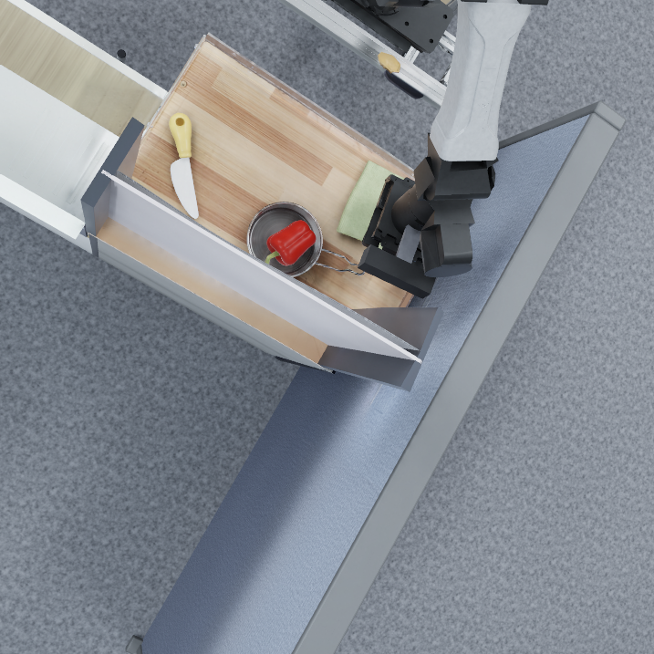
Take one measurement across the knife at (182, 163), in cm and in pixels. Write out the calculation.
Real span ~ 12.4 cm
Endpoints: (178, 112), (186, 211)
Apparent span = sqrt((186 - 178)**2 + (211 - 112)**2) = 99 px
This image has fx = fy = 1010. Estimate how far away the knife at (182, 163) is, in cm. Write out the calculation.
Depth = focal length * real span / apparent span = 1010 * 12.4 / 99 = 126.5 cm
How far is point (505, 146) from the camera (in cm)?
150.0
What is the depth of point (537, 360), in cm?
212.9
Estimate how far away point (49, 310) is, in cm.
180.2
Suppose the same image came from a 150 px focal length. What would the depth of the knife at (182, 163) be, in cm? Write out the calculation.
Depth = focal length * real span / apparent span = 150 * 12.4 / 99 = 18.8 cm
